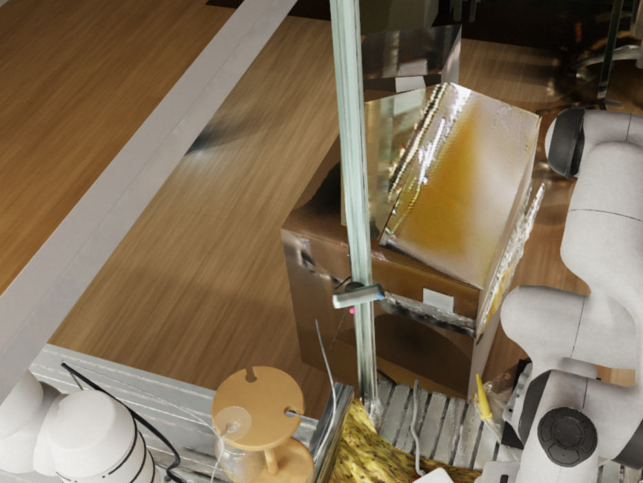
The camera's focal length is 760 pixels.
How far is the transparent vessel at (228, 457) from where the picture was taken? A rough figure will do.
1.3 m

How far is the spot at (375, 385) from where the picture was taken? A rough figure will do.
1.6 m

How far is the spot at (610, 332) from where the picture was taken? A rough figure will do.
1.2 m

